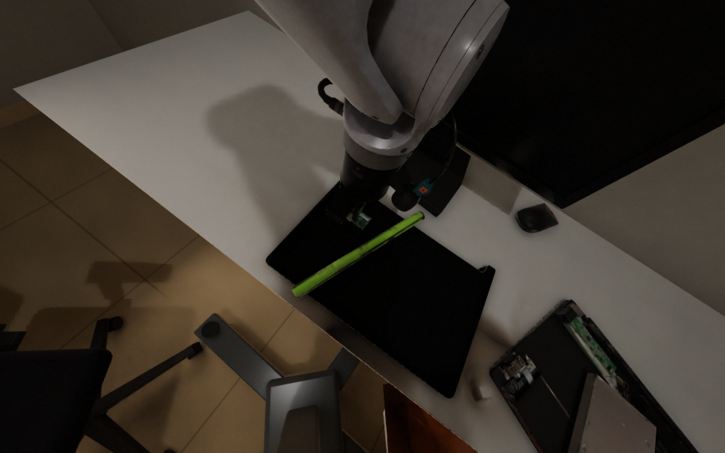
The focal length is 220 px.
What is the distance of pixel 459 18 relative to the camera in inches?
4.61

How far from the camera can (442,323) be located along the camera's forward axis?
1.186ft

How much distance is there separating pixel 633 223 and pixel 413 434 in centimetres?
62.0

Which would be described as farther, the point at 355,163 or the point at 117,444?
the point at 117,444

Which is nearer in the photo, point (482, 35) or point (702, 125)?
point (482, 35)

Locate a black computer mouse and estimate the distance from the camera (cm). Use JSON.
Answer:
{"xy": [529, 216], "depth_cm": 46.9}

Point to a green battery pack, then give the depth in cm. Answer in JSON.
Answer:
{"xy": [349, 257], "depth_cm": 34.7}

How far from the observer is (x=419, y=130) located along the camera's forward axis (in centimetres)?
17.5

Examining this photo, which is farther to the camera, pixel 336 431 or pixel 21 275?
pixel 21 275

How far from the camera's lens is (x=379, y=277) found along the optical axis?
14.68 inches

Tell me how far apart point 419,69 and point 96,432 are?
4.088ft

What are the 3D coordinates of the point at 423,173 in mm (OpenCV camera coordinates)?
(130, -112, 463)

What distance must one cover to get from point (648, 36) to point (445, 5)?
0.245 m

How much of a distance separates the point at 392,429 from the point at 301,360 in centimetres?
70.9

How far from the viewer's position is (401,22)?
0.408ft

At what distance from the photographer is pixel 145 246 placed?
1.013m

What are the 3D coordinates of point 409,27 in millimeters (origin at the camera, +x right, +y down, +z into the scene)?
(27, -113, 124)

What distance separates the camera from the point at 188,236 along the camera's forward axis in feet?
3.509

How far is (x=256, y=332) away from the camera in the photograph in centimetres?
96.2
